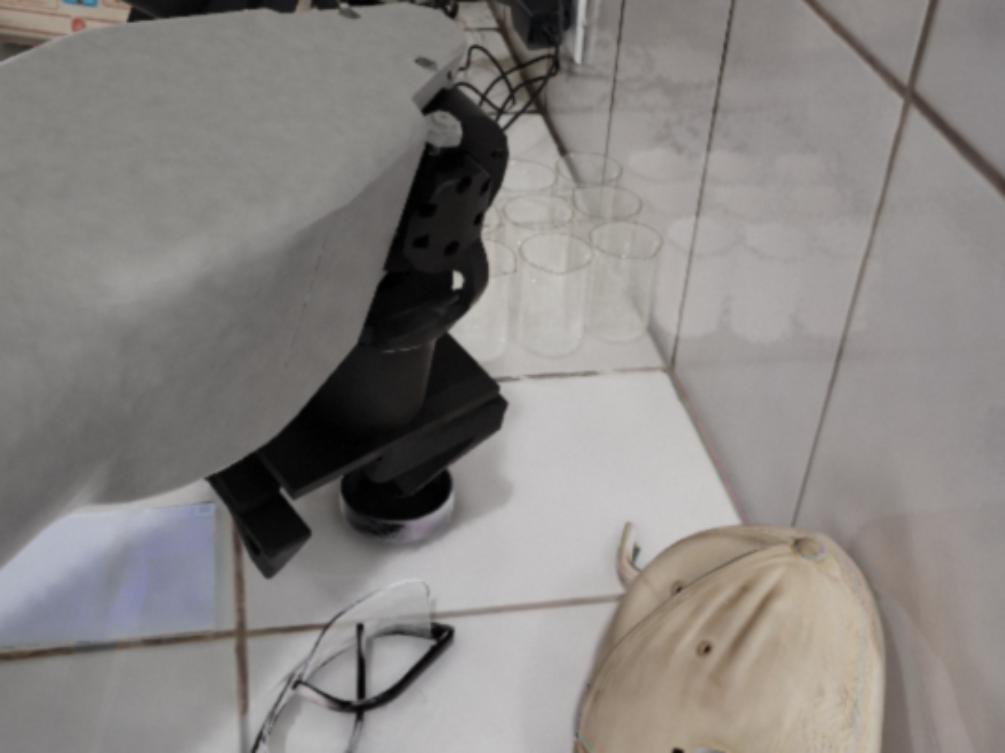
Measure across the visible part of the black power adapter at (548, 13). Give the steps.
Physical size: about 4.8 cm
Edges: (511, 18), (572, 11)
Size in pixels = sqrt((572 - 511)^2 + (18 - 11)^2) = 61 px
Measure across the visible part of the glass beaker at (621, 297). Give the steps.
Physical size: about 8.3 cm
Edges: (619, 342), (627, 220)
Size in pixels = sqrt((627 - 619)^2 + (342 - 220)^2) = 122 px
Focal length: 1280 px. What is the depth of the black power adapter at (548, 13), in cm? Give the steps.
Distance = focal length * physical size / size in pixels = 1280 * 4.8 / 61 = 100.7 cm
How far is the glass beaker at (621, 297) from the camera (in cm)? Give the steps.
Distance = focal length * physical size / size in pixels = 1280 * 8.3 / 122 = 87.1 cm
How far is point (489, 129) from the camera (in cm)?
40.9
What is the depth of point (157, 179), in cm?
29.9
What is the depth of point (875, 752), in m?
0.519
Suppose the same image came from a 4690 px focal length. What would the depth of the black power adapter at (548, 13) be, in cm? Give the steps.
Distance = focal length * physical size / size in pixels = 4690 * 4.8 / 61 = 369.0 cm
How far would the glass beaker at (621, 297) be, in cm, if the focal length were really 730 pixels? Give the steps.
Distance = focal length * physical size / size in pixels = 730 * 8.3 / 122 = 49.7 cm
